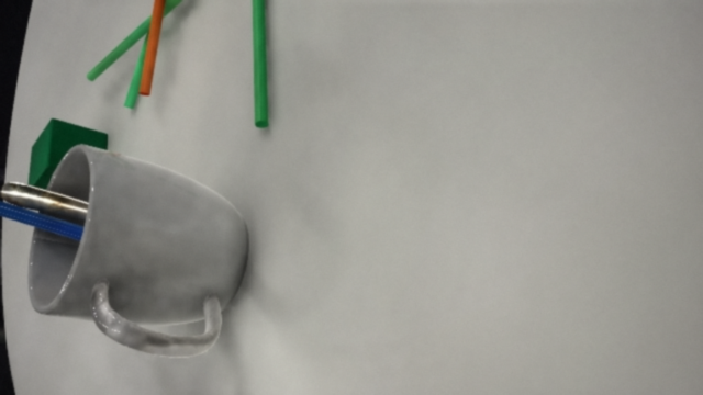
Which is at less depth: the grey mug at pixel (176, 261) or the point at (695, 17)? The point at (695, 17).
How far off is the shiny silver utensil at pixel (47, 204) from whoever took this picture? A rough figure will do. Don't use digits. Forty-five centimetres.
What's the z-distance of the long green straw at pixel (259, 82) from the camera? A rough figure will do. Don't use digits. Forty-eight centimetres.
